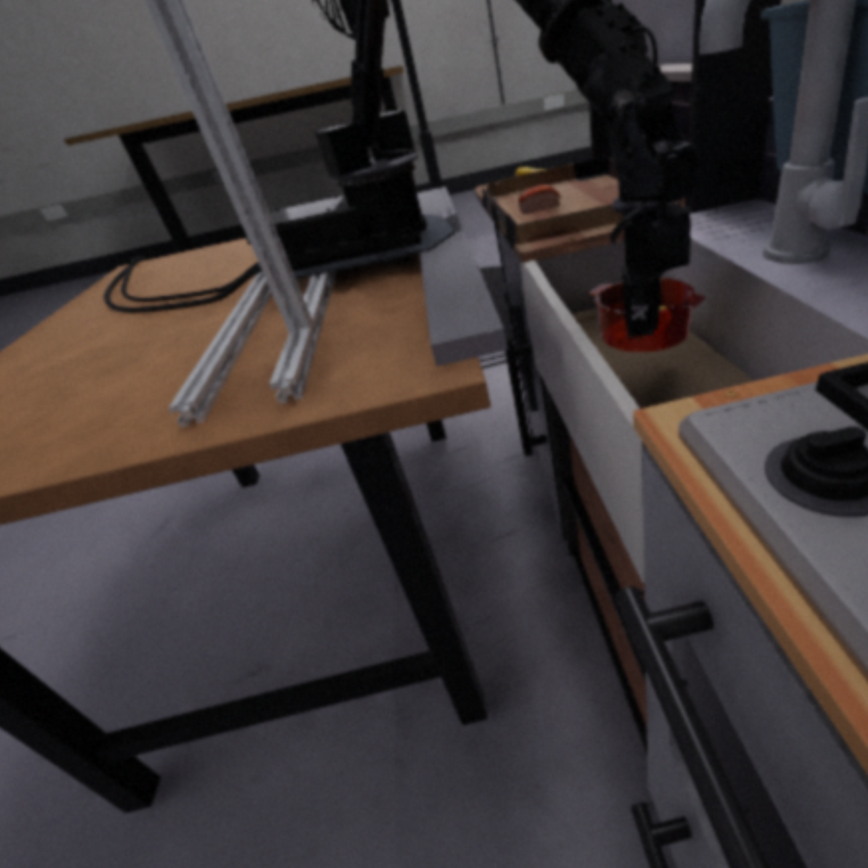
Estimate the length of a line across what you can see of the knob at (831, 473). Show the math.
Real size ≈ 2.8 cm
Endpoints: (825, 431), (835, 500)
Size in pixels = √((835 − 825)² + (500 − 431)²) = 70 px
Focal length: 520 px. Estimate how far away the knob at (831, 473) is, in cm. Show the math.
Distance = focal length × real size ÷ size in pixels = 520 × 2.8 ÷ 70 = 20.8 cm
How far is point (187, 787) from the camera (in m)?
0.683
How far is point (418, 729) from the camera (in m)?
0.691
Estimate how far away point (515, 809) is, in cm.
60.0
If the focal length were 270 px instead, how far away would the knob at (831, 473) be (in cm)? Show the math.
Distance = focal length × real size ÷ size in pixels = 270 × 2.8 ÷ 70 = 10.8 cm
